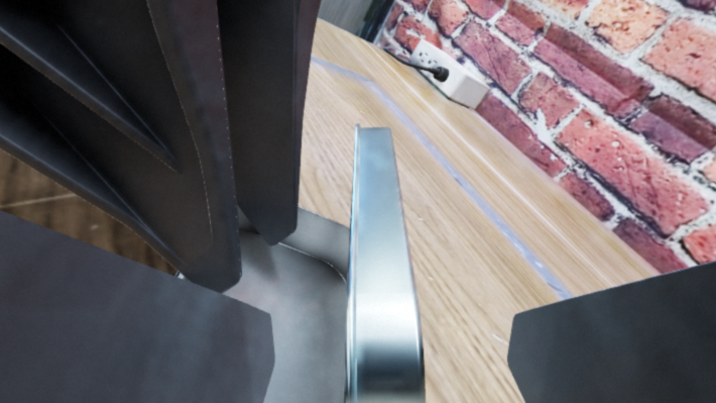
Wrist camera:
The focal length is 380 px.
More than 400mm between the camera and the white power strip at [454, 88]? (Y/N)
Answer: Y
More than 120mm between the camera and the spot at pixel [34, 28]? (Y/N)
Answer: N
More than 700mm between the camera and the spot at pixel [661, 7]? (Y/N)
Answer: N
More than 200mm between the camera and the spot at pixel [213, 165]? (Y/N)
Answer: N
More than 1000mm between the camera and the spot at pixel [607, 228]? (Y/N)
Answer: N
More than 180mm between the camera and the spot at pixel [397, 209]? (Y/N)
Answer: N
